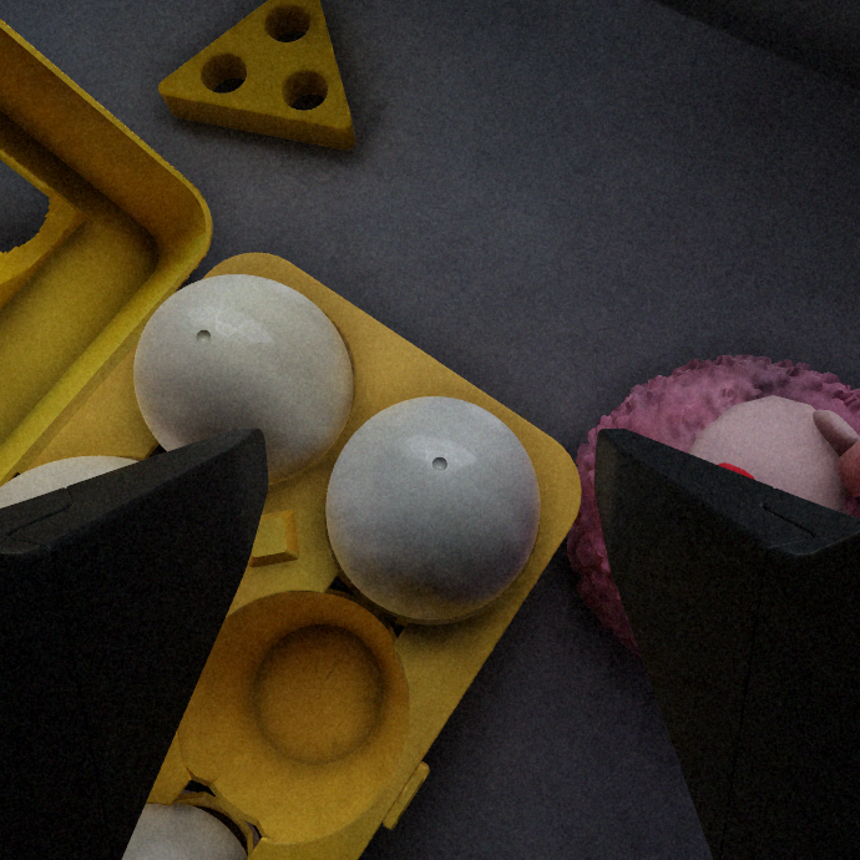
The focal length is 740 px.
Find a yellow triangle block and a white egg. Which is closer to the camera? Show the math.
Yellow triangle block: pixel (271, 61), depth: about 19.3 cm
White egg: pixel (464, 540), depth: about 11.7 cm
Compare the depths: 11.7 < 19.3
Answer: white egg
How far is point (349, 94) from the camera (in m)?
0.203
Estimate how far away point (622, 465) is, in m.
0.096
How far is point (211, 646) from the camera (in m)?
0.093
